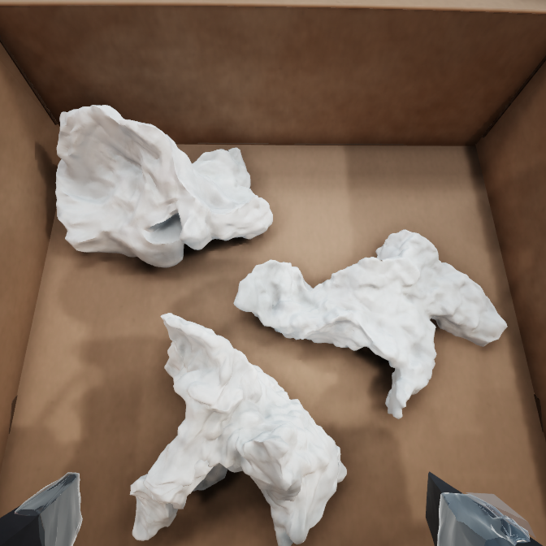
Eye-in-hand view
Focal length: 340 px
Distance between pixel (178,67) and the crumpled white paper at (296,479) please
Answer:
Estimated: 14.0 cm.
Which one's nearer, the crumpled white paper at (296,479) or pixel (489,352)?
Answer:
The crumpled white paper at (296,479) is closer to the camera.
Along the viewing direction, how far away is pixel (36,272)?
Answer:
Close to 13.4 cm.
